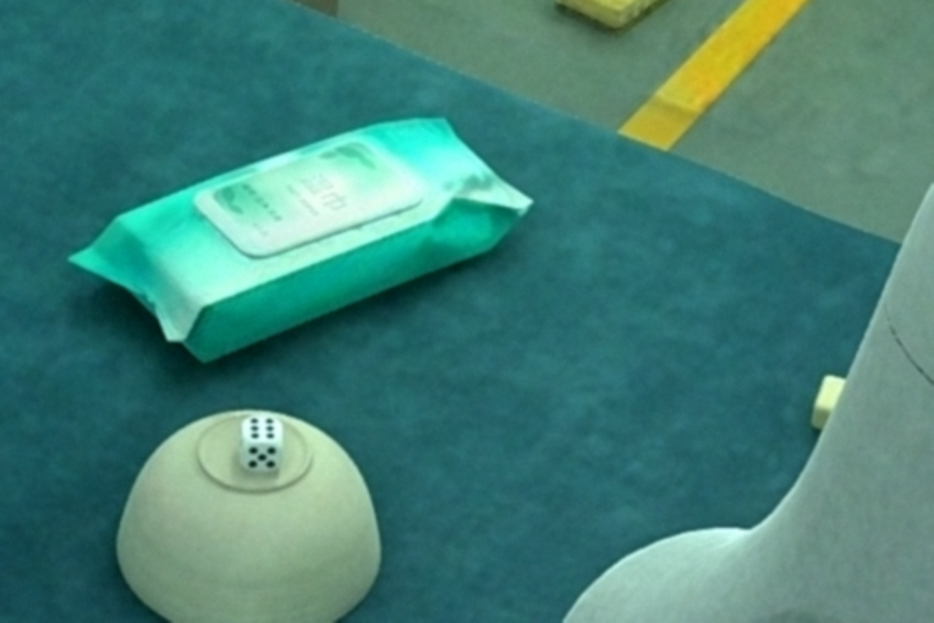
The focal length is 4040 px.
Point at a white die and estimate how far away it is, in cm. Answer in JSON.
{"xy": [254, 447], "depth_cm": 172.7}
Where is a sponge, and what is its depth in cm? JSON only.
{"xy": [606, 5], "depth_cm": 334.1}
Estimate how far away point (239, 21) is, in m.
2.10
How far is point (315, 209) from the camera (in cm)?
190.2
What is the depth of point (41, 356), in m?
1.88
